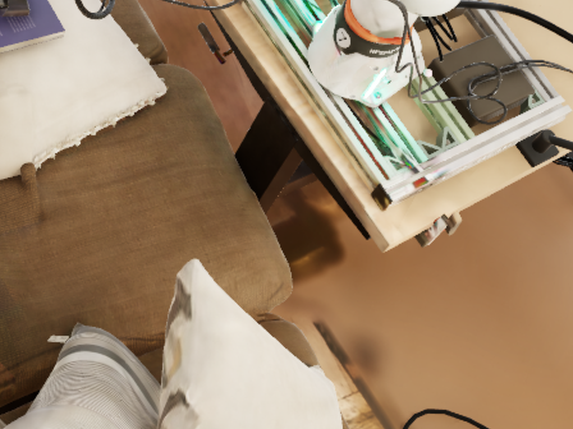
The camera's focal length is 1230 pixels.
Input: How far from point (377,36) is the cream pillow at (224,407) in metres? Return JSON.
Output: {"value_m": 0.66}
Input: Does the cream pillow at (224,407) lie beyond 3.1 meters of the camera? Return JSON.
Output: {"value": false}
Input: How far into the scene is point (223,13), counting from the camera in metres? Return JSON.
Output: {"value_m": 2.18}
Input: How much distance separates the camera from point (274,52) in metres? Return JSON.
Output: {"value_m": 2.16}
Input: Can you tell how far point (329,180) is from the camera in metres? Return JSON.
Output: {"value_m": 2.14}
